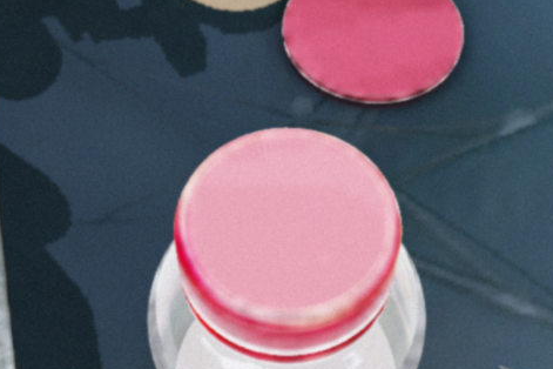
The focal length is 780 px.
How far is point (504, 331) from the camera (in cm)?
30.7
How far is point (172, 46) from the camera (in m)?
0.376
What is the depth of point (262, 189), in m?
0.134
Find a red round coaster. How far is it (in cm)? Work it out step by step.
Pixel: (361, 47)
Endpoints: (283, 32), (463, 32)
Size in the image = 463 − 283 = 180 px
Physical size ≈ 8.7 cm
Distance from the camera = focal length × physical size ÷ size in the image = 780 × 8.7 ÷ 180 = 37.7 cm
